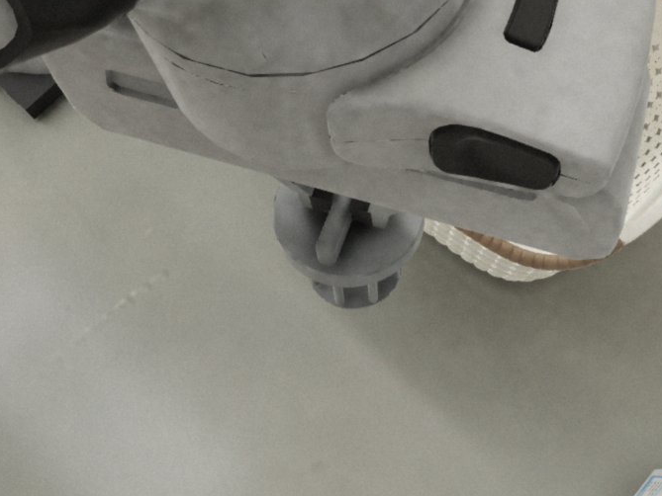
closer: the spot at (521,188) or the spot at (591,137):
The spot at (591,137)
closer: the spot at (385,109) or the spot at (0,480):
The spot at (385,109)
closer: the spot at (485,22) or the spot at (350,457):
The spot at (485,22)
